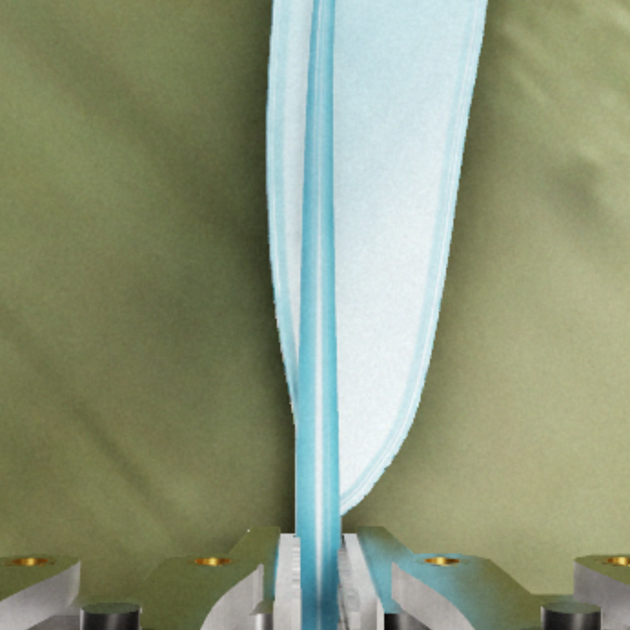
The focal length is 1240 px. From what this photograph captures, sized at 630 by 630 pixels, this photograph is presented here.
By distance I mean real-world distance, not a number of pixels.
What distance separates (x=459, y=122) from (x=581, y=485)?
6.7 centimetres

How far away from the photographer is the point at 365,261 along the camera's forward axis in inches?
7.93

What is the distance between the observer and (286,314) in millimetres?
200

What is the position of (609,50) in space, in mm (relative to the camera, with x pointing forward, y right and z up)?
(227, 54, 49)

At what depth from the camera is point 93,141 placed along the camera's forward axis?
0.224m

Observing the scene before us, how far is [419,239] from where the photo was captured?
0.662ft

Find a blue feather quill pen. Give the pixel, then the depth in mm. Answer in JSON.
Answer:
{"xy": [345, 297], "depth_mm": 201}

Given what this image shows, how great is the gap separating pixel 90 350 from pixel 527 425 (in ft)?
0.257

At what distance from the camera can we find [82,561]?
0.715 ft

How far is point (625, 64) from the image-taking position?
0.743 feet

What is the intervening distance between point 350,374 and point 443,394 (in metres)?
0.028

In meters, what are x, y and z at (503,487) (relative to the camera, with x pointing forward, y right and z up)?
(0.220, 0.033, -0.030)

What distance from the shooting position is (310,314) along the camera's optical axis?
0.198 m

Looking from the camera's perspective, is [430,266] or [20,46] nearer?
[430,266]

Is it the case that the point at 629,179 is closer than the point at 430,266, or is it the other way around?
the point at 430,266

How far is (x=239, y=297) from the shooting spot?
22.2 cm
